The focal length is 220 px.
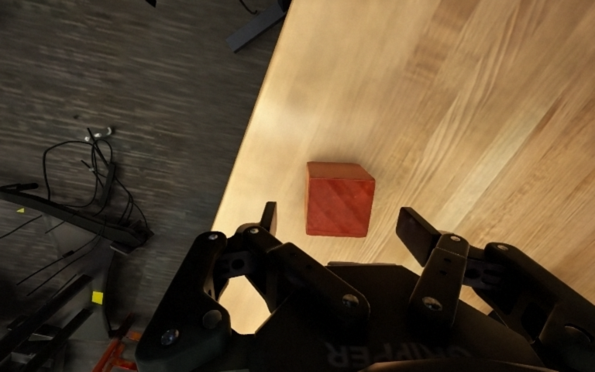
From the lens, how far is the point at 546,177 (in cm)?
21.3

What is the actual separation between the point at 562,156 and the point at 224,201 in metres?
0.325

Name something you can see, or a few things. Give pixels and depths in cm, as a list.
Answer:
- red cube (335,197): 16.6 cm

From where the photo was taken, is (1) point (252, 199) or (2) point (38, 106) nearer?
(1) point (252, 199)

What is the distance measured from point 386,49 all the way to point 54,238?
73.90 inches

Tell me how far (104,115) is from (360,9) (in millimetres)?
1462

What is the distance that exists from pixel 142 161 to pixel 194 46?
0.674 metres

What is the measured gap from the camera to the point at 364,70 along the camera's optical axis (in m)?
0.183

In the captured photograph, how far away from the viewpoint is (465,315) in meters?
0.071

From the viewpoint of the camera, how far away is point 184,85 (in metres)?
1.101

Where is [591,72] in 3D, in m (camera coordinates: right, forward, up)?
(0.243, 0.182, 0.094)

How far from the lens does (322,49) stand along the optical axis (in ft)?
0.583

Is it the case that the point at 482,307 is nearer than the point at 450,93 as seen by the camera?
No

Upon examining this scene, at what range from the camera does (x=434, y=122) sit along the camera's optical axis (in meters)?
0.196

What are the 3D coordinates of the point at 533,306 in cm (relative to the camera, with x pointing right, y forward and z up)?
(9.2, 8.6, -4.7)

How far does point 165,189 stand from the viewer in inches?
50.99

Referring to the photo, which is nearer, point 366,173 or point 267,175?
point 366,173

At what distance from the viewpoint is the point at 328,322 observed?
0.066 meters
